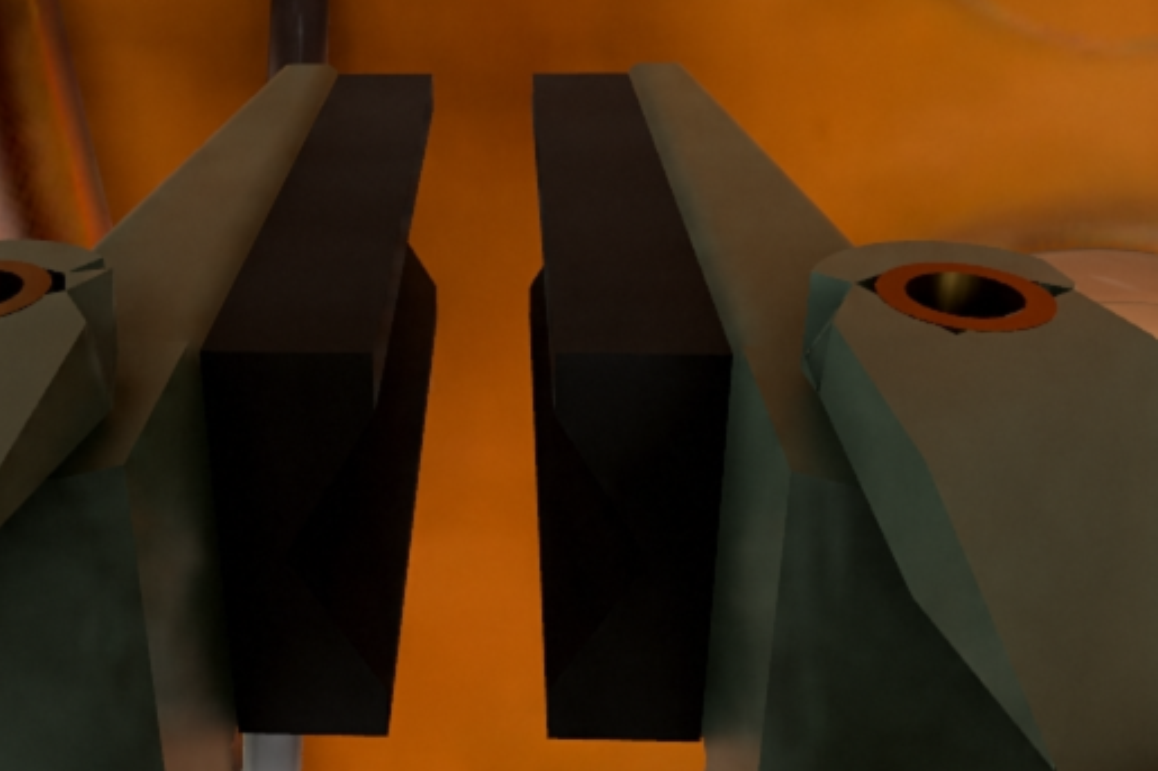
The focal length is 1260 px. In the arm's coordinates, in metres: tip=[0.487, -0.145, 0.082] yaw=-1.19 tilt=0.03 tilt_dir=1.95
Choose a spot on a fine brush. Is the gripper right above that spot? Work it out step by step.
Fine brush: pixel (306, 12)
Where the gripper would land: (499, 74)
Offset right in the image ≈ -0.020 m
Offset up in the image ≈ 0.009 m
Image right, in the arm's axes = (cos(yaw), sin(yaw)) = (cos(-1.19), sin(-1.19)) = (0.372, -0.928)
Image up, in the arm's axes = (-sin(yaw), cos(yaw)) = (0.928, 0.372)
Move = offset right * image right + offset up * image up = -0.020 * (0.372, -0.928) + 0.009 * (0.928, 0.372) = (0.001, 0.022) m
New position = tip + move = (0.487, -0.145) + (0.001, 0.022) = (0.488, -0.123) m
Distance to move = sqrt(0.001^2 + 0.022^2) = 0.022 m
Lined up (within 0.02 m)? 0.022 >= 0.02, so no
